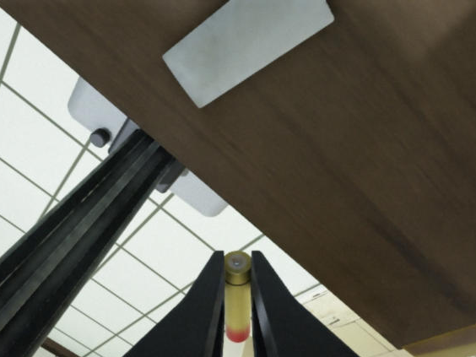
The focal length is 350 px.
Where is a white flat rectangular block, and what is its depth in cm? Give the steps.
Location: (229, 36)
Edges: (227, 3), (267, 64)
Size in the image = sqrt((267 - 227)^2 + (64 - 3)^2) = 73 px
Actual size: about 2.6 cm
Distance from the camera = focal length * actual size / size in the image = 350 * 2.6 / 73 = 12.5 cm
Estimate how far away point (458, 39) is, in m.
0.120
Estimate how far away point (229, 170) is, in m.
0.173
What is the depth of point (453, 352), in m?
0.215
